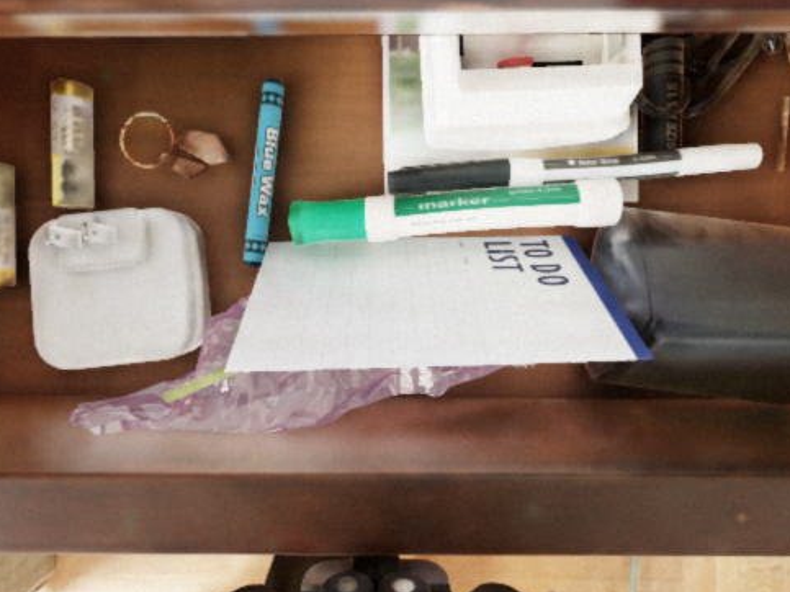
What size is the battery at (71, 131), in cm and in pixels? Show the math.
True size ~ 5.0 cm
Opposite edges: (71, 80), (73, 209)
Size in pixels = sqrt((73 - 71)**2 + (209 - 80)**2) = 129 px
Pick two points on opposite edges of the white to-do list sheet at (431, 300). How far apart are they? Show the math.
True size ~ 12.5 cm
Opposite edges: (247, 306), (613, 296)
Size in pixels = sqrt((613 - 247)**2 + (306 - 296)**2) = 366 px
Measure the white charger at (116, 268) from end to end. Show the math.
True size ~ 5.7 cm
Opposite edges: (111, 209), (126, 362)
Size in pixels = sqrt((126 - 111)**2 + (362 - 209)**2) = 154 px
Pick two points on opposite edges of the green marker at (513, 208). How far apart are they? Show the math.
True size ~ 9.2 cm
Opposite edges: (364, 220), (622, 200)
Size in pixels = sqrt((622 - 364)**2 + (220 - 200)**2) = 259 px
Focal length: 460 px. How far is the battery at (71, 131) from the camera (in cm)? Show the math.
Distance from the camera = focal length * true size / size in pixels = 460 * 5.0 / 129 = 17.8 cm
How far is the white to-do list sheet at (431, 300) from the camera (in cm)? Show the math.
Distance from the camera = focal length * true size / size in pixels = 460 * 12.5 / 366 = 15.7 cm
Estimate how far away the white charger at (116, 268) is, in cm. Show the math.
Distance from the camera = focal length * true size / size in pixels = 460 * 5.7 / 154 = 17.0 cm
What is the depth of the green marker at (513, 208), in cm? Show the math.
Distance from the camera = focal length * true size / size in pixels = 460 * 9.2 / 259 = 16.3 cm
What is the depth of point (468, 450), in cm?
13.1
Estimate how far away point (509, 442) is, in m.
0.138
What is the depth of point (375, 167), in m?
0.192
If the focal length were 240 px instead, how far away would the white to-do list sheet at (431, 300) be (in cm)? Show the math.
Distance from the camera = focal length * true size / size in pixels = 240 * 12.5 / 366 = 8.2 cm
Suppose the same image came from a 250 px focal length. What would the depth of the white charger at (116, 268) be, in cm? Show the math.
Distance from the camera = focal length * true size / size in pixels = 250 * 5.7 / 154 = 9.3 cm
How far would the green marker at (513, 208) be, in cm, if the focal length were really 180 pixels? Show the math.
Distance from the camera = focal length * true size / size in pixels = 180 * 9.2 / 259 = 6.4 cm
